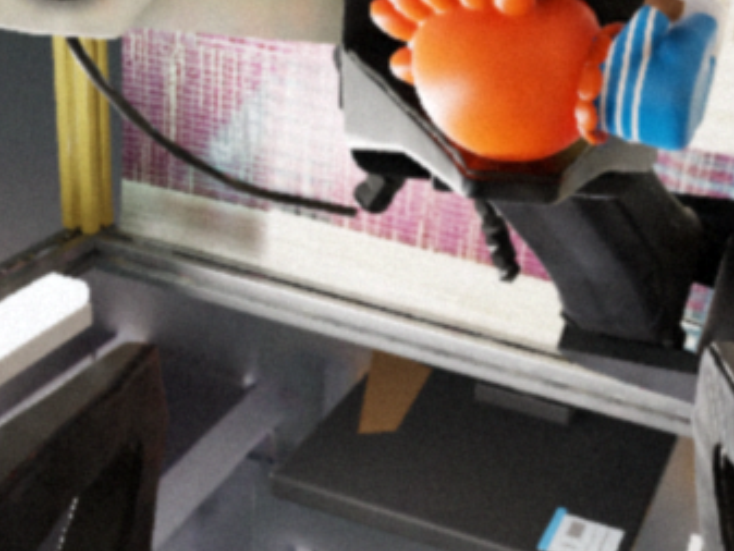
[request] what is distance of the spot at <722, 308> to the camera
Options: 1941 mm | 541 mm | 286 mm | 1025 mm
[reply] 541 mm
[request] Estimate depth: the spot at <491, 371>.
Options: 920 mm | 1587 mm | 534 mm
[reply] 920 mm
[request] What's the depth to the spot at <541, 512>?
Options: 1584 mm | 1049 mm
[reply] 1049 mm
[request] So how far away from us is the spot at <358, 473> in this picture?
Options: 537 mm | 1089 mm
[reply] 1089 mm
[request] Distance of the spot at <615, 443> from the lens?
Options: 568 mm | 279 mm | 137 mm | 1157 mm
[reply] 1157 mm
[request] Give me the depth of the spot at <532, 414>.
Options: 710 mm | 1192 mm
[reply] 1192 mm
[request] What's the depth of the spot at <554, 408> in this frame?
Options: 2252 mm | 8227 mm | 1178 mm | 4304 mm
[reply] 1178 mm
